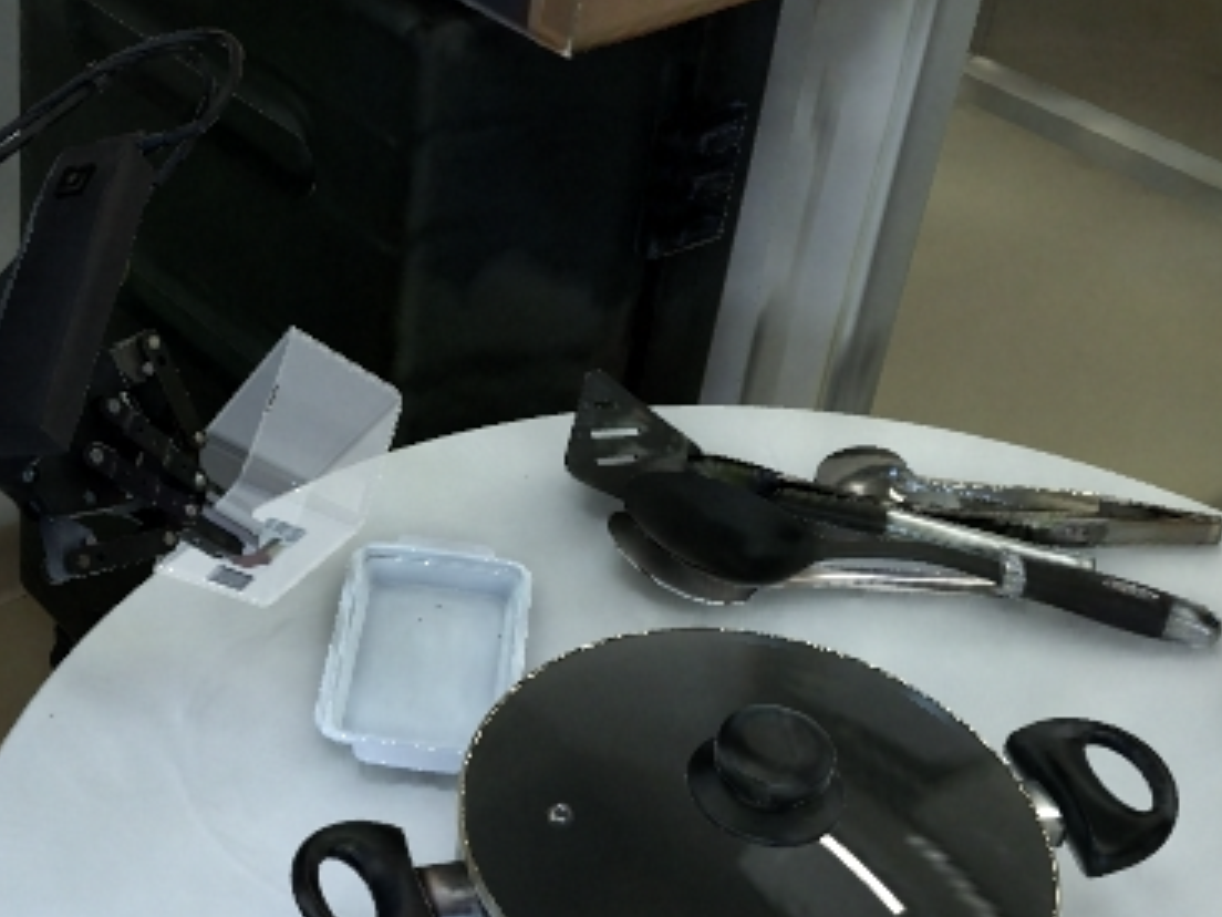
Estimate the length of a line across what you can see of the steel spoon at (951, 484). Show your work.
Actual size: about 16.2 cm
Edges: (821, 461), (1094, 511)
Size in pixels = sqrt((1094 - 821)^2 + (511 - 461)^2) = 278 px
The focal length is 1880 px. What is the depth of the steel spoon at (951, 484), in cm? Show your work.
Distance from the camera = focal length * actual size / size in pixels = 1880 * 16.2 / 278 = 109.6 cm
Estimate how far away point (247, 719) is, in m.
0.96
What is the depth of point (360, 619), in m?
1.01
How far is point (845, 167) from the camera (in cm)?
146.1
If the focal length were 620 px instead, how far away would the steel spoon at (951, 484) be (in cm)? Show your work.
Distance from the camera = focal length * actual size / size in pixels = 620 * 16.2 / 278 = 36.1 cm
